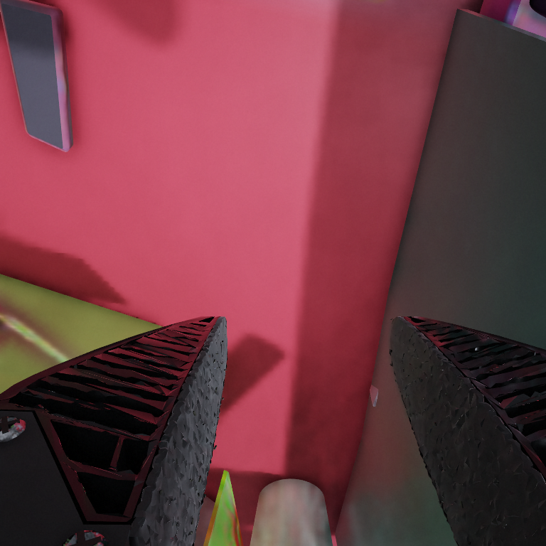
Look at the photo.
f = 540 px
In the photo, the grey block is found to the left of the gripper.
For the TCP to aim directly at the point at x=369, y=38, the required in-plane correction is 3.6 centimeters right and 6.9 centimeters up.
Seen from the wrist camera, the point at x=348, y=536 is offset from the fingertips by 5.0 centimeters right.
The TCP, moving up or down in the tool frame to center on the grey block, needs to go 6.3 centimeters up.
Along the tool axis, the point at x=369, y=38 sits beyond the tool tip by 16.2 centimeters.
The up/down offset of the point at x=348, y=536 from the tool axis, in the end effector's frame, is 28.2 centimeters down.
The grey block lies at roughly 24.6 centimeters from the camera.
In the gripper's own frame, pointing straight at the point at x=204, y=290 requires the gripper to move down.
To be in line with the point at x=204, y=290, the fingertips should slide 5.0 centimeters left.
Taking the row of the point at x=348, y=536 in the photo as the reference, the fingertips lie above it.
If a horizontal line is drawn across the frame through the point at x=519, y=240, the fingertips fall below it.
